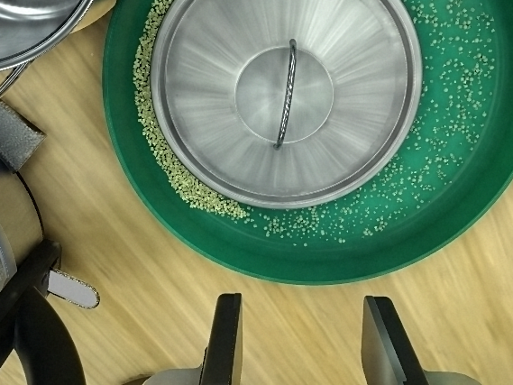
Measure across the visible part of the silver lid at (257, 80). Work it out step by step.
Real span ≈ 12.1 cm
Opposite edges: (149, 80), (422, 80)
Apparent span = 422 − 149 = 273 px
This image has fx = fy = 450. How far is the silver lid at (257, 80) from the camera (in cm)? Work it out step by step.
Distance from the camera = focal length × real span / apparent span = 450 × 12.1 / 273 = 19.9 cm
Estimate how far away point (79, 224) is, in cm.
24.4
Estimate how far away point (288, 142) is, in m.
0.207
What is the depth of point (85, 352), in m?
0.287
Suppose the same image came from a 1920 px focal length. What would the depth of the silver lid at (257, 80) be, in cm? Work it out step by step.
Distance from the camera = focal length × real span / apparent span = 1920 × 12.1 / 273 = 85.1 cm
